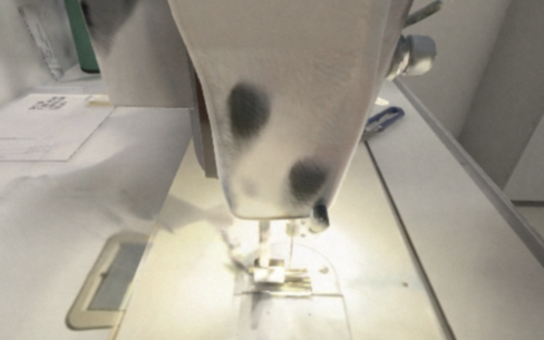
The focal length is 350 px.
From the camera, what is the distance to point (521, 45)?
4.619 ft

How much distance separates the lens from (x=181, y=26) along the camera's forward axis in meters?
0.105

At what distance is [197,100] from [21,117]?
35.9cm

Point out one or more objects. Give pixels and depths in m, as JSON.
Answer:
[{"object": "metal knob", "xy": [420, 49], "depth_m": 0.162}, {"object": "white paper sheets", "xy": [20, 128], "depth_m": 0.366}, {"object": "dark blue thread snips", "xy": [370, 123], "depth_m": 0.384}]

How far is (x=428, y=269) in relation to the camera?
21.6 cm

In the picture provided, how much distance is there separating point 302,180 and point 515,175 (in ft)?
5.129

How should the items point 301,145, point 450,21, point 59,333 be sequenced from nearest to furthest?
1. point 301,145
2. point 59,333
3. point 450,21

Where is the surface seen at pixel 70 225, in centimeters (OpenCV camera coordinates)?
(-14.3, 4.0, 24.2)

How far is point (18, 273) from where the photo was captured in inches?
8.01

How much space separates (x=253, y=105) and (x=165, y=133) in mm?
272

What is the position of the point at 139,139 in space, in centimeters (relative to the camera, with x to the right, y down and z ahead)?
(-13.3, -2.9, 35.3)

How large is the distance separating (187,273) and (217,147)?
111mm

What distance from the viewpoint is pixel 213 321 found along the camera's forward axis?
17.8cm

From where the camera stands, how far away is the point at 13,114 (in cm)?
39.6

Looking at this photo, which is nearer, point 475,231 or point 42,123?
point 475,231

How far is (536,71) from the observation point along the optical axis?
4.297ft

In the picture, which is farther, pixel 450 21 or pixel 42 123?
pixel 450 21

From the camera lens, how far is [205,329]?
174 mm
